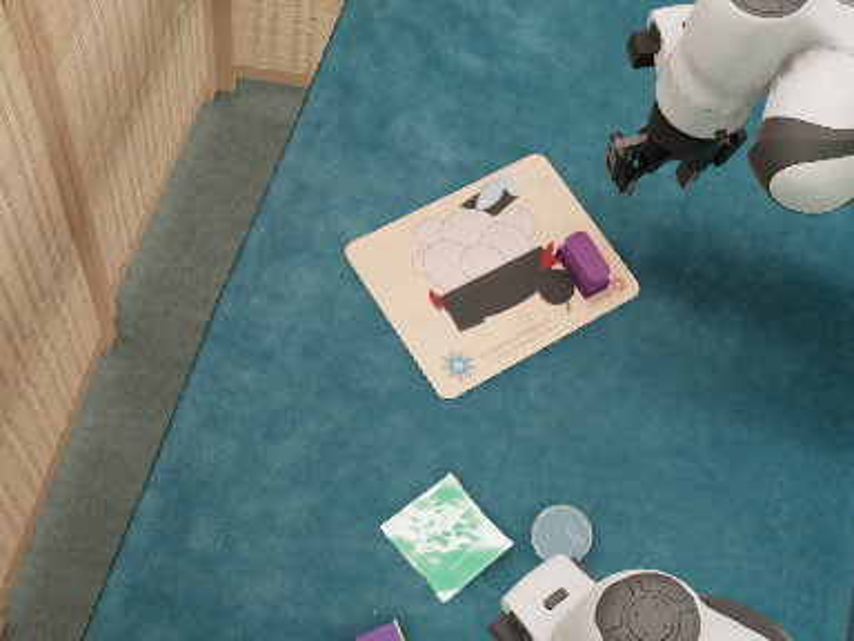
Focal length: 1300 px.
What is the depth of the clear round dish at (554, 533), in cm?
132.2
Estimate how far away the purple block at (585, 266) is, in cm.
138.1
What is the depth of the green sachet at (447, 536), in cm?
127.3
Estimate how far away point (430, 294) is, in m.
1.38
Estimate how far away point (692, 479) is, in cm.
134.6
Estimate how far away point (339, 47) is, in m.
1.48
